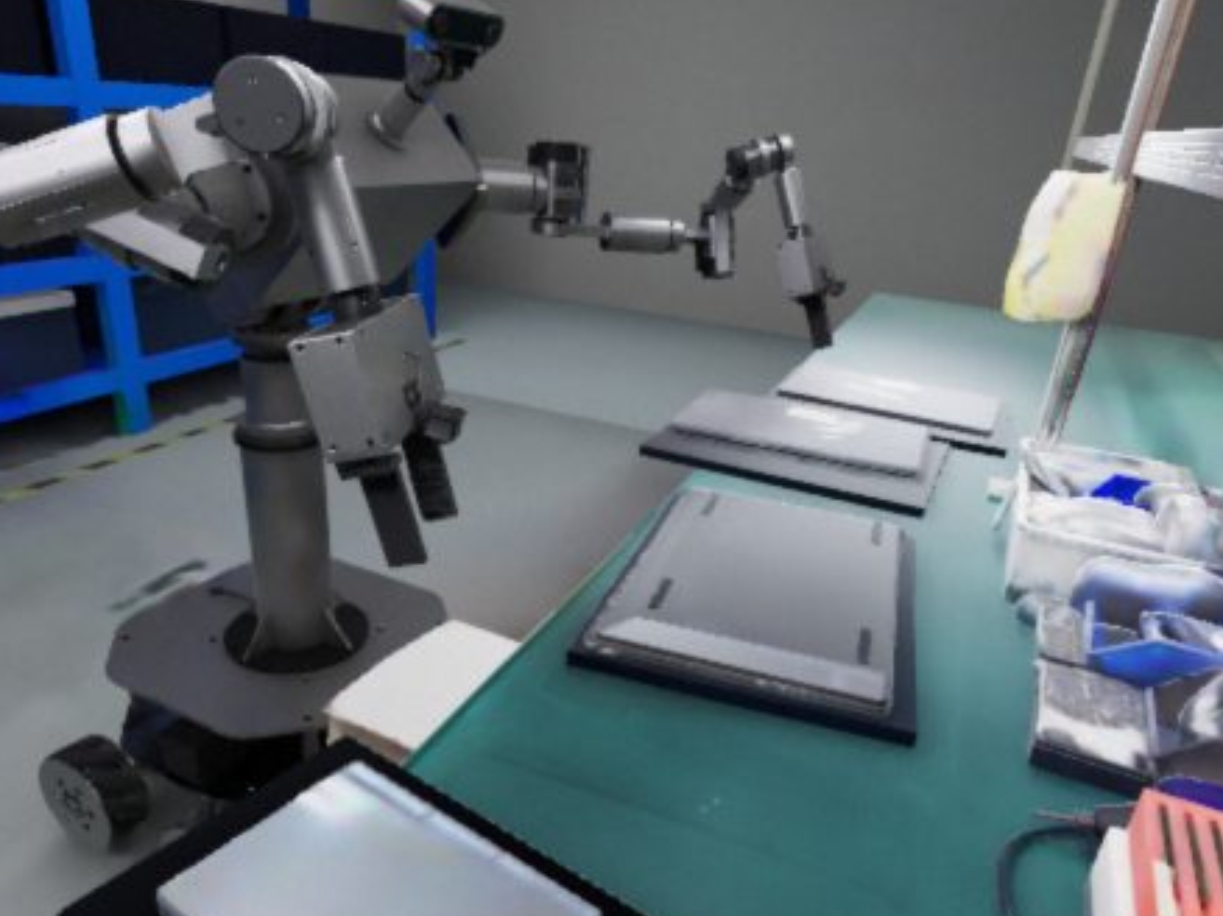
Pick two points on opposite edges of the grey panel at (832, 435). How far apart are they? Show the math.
Physical size: about 36.6 cm
Endpoints: (690, 407), (923, 453)
Size in pixels = sqrt((923 - 690)^2 + (453 - 407)^2) = 237 px
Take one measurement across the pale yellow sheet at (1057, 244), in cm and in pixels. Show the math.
Physical size: about 11.7 cm
Endpoints: (1022, 235), (1107, 258)
Size in pixels = sqrt((1107 - 1022)^2 + (258 - 235)^2) = 88 px
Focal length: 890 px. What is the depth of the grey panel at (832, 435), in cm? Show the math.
Distance = focal length * physical size / size in pixels = 890 * 36.6 / 237 = 137.4 cm
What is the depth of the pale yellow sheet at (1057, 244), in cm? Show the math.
Distance = focal length * physical size / size in pixels = 890 * 11.7 / 88 = 118.3 cm
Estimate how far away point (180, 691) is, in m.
1.444
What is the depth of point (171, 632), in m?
1.594
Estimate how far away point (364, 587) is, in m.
1.786
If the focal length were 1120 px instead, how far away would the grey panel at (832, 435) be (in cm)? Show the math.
Distance = focal length * physical size / size in pixels = 1120 * 36.6 / 237 = 173.0 cm
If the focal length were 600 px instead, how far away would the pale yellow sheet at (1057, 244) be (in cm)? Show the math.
Distance = focal length * physical size / size in pixels = 600 * 11.7 / 88 = 79.8 cm
